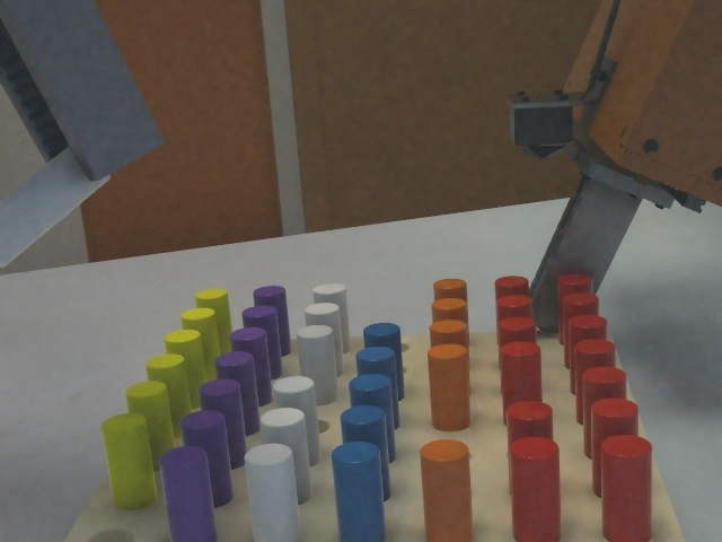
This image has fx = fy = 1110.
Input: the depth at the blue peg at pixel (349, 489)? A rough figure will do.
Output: That's 32 cm.
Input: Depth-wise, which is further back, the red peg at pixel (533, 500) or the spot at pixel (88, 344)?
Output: The spot at pixel (88, 344) is further away.
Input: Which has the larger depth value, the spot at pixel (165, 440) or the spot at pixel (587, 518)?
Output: The spot at pixel (165, 440), by depth.
